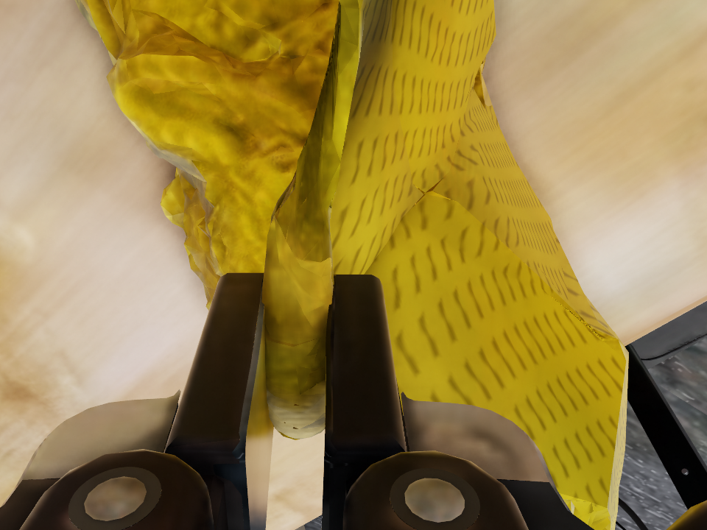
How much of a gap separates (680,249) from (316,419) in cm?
15.3

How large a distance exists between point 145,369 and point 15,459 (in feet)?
0.26

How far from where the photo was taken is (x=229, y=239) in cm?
16.3

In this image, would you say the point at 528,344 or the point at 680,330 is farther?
the point at 680,330

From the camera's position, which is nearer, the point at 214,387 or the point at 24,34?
the point at 214,387

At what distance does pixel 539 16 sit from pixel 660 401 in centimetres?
103.1

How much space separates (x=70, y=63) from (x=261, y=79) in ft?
0.17

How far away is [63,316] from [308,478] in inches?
4.53

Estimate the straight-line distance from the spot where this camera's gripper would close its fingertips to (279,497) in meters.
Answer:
0.19

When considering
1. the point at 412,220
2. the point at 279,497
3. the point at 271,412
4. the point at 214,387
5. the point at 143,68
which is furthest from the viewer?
the point at 279,497

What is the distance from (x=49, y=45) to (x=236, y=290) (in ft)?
0.37

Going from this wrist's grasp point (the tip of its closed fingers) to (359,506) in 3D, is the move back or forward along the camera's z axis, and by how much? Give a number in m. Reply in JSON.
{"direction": "back", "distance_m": 0.046}

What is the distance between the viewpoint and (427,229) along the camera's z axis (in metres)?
0.11

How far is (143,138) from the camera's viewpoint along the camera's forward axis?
160 mm

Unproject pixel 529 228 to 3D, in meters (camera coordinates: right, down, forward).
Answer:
(0.040, -0.008, 0.135)

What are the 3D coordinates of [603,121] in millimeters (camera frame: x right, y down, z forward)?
(67, -39, 161)

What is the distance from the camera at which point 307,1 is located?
0.435 feet

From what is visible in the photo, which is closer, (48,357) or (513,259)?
(513,259)

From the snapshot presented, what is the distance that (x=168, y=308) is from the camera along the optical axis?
0.19 meters

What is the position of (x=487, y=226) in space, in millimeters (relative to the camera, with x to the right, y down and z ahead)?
(26, -8, 118)

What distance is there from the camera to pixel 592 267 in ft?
0.61

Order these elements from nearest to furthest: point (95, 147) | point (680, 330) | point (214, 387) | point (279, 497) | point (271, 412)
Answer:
point (214, 387) < point (271, 412) < point (95, 147) < point (279, 497) < point (680, 330)

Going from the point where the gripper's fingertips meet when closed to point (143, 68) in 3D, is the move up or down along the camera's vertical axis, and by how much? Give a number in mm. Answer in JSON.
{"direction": "up", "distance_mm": 57}

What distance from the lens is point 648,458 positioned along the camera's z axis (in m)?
1.72

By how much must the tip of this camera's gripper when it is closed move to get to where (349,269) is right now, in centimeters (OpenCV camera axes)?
(0.7, -1.0, 1.6)

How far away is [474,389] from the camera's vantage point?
10.7cm

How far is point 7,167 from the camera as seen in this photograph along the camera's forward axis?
16.4cm
